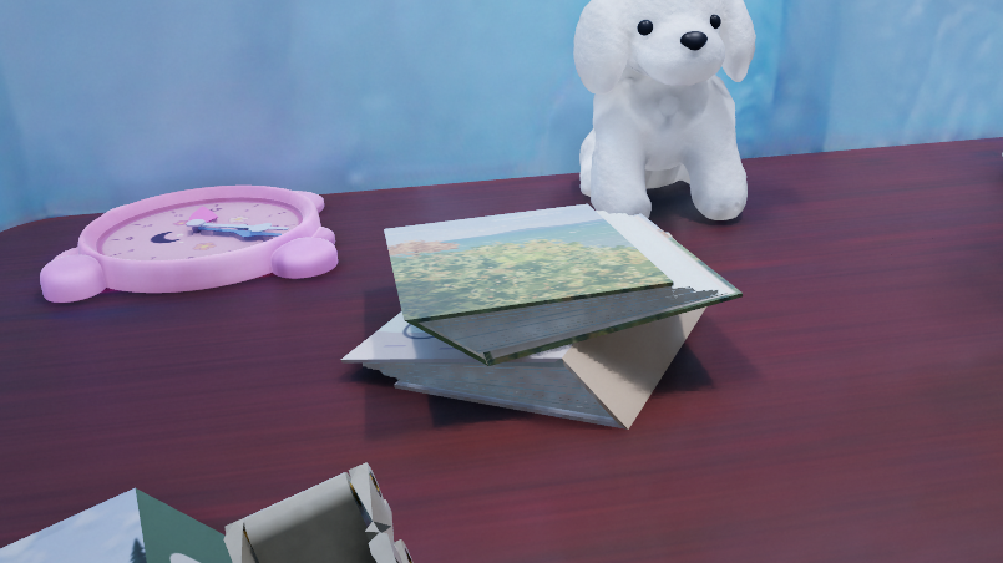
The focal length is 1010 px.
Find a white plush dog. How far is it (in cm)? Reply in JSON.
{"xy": [663, 85], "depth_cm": 75.2}
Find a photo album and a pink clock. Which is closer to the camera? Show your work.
Photo album: pixel (626, 272), depth ≈ 53.7 cm
Pink clock: pixel (229, 223), depth ≈ 76.7 cm
Depths: 53.7 < 76.7
Closer: photo album
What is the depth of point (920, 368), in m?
0.552
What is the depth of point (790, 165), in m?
0.900
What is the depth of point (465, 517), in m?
0.441
